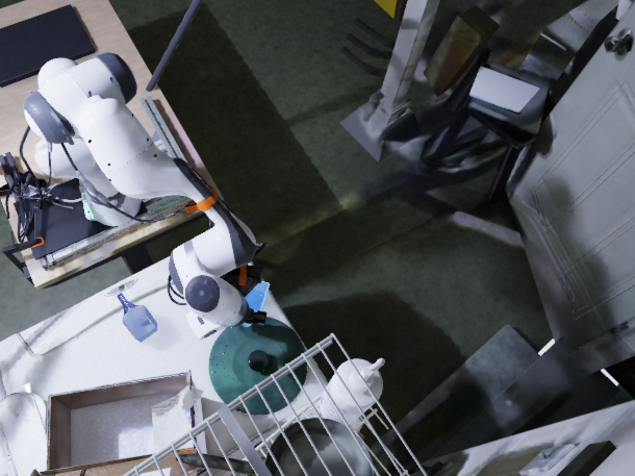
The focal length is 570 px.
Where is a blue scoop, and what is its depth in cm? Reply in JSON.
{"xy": [134, 322], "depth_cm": 145.9}
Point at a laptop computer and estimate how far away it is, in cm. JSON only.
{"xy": [39, 35], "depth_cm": 200.9}
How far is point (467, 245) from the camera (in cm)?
265.0
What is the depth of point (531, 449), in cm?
114.8
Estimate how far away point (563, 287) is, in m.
2.34
